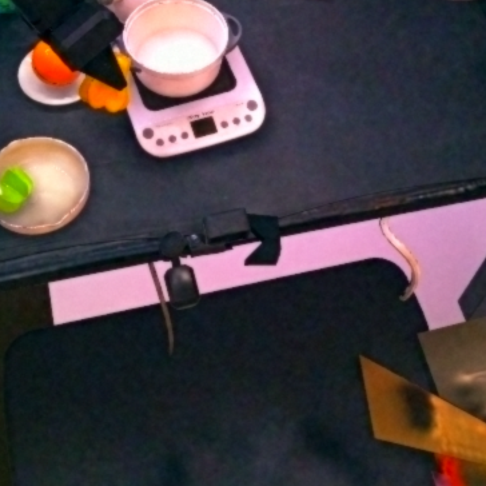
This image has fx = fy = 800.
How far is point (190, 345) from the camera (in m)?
1.048
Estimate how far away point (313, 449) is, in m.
0.981
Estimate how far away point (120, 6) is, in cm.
100.5
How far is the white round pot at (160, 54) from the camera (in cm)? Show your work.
Physical size ≈ 12.2 cm
Opposite edges: (131, 13), (218, 71)
Size in pixels = √((218 − 131)² + (71 − 13)²) = 105 px
Distance = focal length × physical size ÷ size in pixels = 800 × 12.2 ÷ 105 = 93.0 cm
